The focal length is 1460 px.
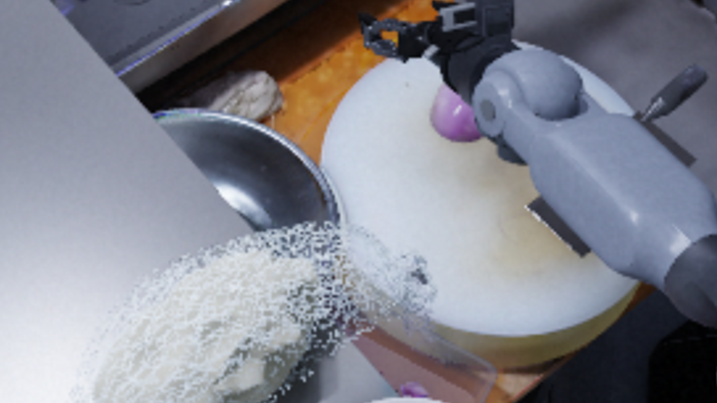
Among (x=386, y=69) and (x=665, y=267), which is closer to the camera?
(x=665, y=267)

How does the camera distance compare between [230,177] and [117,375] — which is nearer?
[117,375]

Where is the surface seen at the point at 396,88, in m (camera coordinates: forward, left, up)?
(1.824, -0.048, 0.142)

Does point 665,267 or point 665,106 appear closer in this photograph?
point 665,267

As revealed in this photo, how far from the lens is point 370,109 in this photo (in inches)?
71.03

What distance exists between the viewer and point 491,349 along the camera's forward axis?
1695 millimetres

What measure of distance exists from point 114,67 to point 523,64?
2.133ft

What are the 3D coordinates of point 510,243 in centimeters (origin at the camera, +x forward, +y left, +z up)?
(172.5, -17.9, -5.0)

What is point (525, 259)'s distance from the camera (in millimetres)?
1717

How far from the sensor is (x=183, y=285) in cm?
119.4

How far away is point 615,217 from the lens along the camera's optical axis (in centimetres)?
122.3

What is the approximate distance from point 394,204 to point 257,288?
570 mm

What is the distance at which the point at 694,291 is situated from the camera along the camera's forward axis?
3.870 ft

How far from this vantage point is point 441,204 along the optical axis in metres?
1.74

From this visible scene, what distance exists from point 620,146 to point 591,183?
54mm

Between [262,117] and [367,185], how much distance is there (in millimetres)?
213

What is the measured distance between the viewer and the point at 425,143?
178.6cm

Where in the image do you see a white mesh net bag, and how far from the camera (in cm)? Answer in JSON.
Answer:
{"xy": [254, 322], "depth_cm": 116.9}
